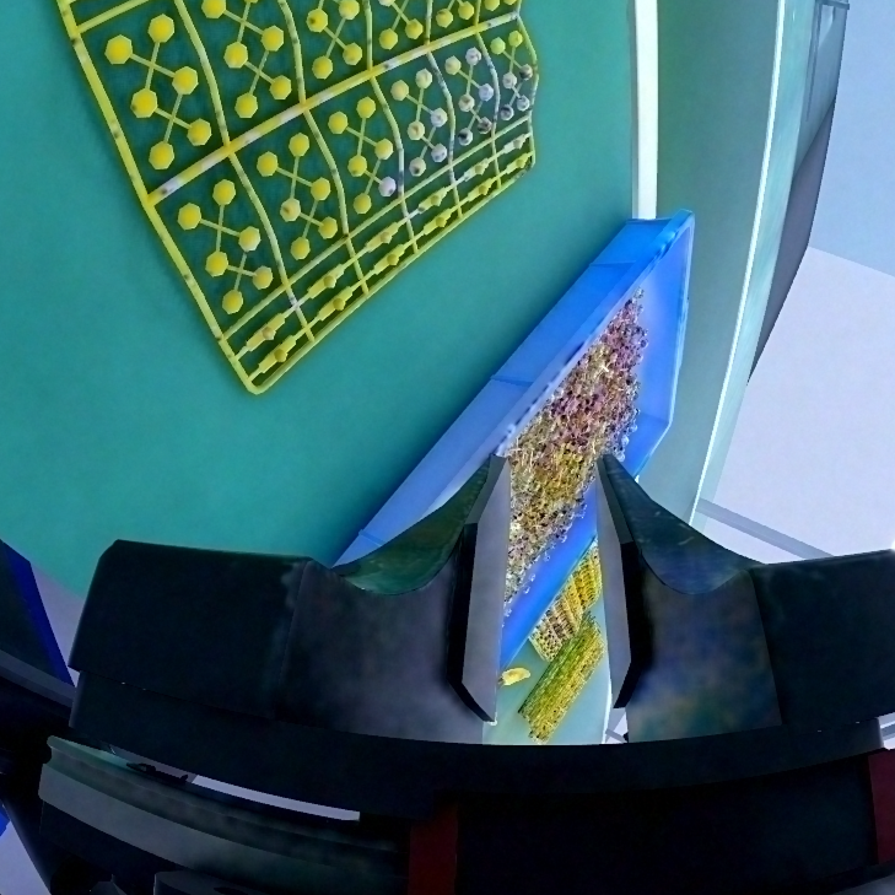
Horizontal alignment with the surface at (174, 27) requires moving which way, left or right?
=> left
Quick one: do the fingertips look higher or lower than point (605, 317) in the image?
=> lower
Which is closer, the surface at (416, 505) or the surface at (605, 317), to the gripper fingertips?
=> the surface at (416, 505)
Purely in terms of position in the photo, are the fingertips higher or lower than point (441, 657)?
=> higher
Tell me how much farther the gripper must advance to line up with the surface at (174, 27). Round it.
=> about 4 inches
